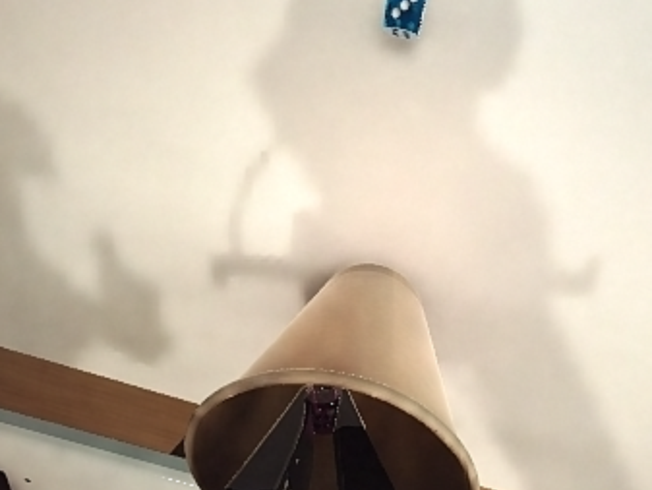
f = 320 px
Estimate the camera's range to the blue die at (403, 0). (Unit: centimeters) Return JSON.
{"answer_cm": 11.1}
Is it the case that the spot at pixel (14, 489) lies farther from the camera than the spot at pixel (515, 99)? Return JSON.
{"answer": true}
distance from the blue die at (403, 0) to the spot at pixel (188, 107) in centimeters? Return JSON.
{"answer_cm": 9.2}
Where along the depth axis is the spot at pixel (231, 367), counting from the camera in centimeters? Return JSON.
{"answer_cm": 19.4}
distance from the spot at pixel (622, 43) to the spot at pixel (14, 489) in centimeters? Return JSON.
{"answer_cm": 52.4}
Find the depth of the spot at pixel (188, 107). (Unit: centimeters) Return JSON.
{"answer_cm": 15.2}
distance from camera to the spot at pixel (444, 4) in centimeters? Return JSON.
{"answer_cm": 11.8}
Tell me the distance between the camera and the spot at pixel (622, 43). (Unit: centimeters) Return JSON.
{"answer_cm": 10.6}
